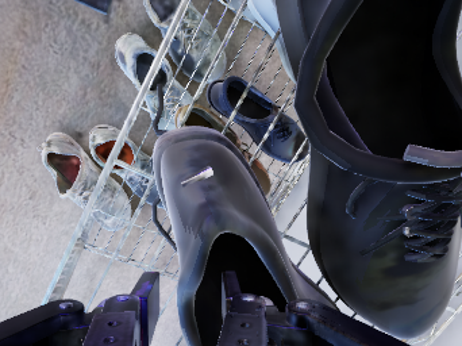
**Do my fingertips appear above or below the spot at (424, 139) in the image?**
Below.

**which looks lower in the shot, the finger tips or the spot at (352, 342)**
The spot at (352, 342).

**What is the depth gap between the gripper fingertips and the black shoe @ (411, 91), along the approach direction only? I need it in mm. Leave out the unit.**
43

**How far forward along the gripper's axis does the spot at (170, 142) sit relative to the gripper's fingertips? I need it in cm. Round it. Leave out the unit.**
4

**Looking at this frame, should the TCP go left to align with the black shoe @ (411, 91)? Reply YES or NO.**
NO.

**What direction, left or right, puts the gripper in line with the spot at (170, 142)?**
left

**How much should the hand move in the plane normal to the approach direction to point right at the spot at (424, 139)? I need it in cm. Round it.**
right by 16, up by 9

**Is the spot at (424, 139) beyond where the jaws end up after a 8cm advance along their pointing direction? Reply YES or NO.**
NO.

